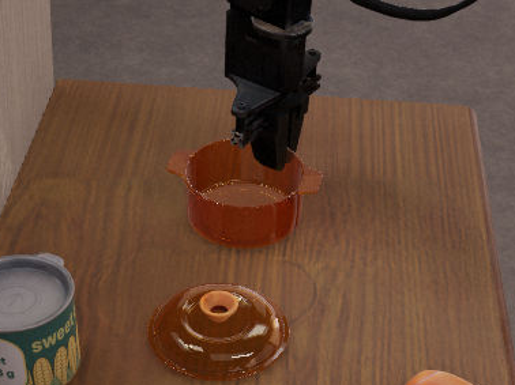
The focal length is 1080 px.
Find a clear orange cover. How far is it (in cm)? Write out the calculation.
Location: (207, 320)
Endpoints: (147, 331), (289, 331)
Size in the image = 289 - 147 = 142 px
Physical size ~ 8.8 cm
Distance from the camera = focal length * physical size / size in the image = 1080 * 8.8 / 142 = 66.9 cm
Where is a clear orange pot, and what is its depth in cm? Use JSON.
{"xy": [264, 196], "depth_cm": 77.9}
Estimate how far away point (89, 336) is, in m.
0.663
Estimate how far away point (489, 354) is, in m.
0.671
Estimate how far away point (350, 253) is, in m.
0.739
